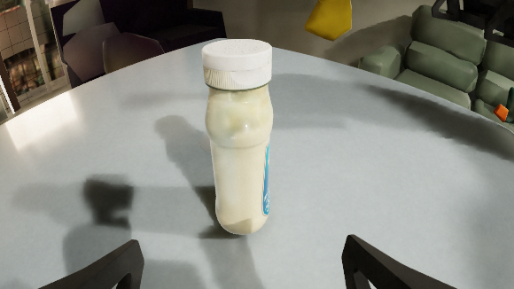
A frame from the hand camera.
How should the TCP move vertically in its camera image, up or down, to point straight at the bottle at (x=236, y=136)? Direction: up.
What's the forward offset of the bottle at (x=236, y=136) from the fingertips along the tool axis? Roughly is fine. Approx. 6 centimeters.
Work out how far left or right the surface at (x=42, y=188) is from the claw. Roughly is fine. 23 centimeters left, approximately.
How far ahead of your fingertips is the surface at (x=42, y=188), counting only the way the gripper faces? Roughly is fine. The surface at (x=42, y=188) is 13 centimeters ahead.
How far is it, along the gripper's heading, from the fingertips to the surface at (x=510, y=165)? Roughly is fine. Roughly 15 centimeters ahead of the tips.
